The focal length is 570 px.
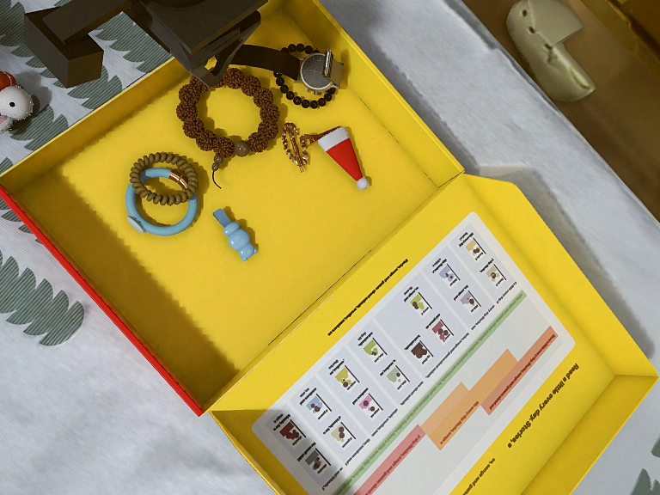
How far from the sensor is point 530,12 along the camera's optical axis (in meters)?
1.234

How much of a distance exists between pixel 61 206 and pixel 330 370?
0.942 ft

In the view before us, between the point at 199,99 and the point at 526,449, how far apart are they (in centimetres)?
47.1

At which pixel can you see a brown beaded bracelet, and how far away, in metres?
(263, 134), 0.567 metres

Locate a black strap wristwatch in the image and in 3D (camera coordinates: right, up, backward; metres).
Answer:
(314, 65), at (-0.016, 0.188, -0.593)

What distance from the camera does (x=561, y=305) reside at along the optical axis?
59.3 cm

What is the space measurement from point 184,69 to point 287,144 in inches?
4.87

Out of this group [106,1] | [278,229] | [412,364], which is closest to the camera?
[106,1]

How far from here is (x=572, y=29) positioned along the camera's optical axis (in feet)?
4.092

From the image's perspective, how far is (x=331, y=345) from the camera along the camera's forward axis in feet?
1.678

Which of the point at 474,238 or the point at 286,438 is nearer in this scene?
the point at 286,438

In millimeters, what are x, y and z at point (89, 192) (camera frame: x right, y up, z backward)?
(-223, 52, -534)

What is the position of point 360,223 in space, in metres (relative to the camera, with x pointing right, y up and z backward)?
(0.032, 0.024, -0.594)

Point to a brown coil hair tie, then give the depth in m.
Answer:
(190, 192), 0.535 m

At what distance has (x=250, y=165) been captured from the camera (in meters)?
0.576

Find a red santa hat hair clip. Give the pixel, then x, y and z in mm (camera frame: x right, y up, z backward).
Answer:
(344,149), at (15, 100, -588)

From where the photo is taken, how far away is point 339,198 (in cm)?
59.3

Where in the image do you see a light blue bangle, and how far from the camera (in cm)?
(190, 217), 54.3 cm

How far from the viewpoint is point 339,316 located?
517 millimetres

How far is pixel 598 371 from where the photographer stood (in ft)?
1.966

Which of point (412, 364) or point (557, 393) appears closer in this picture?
point (412, 364)

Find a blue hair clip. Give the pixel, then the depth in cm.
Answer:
(237, 235), 54.7 cm

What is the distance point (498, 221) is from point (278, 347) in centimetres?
25.5
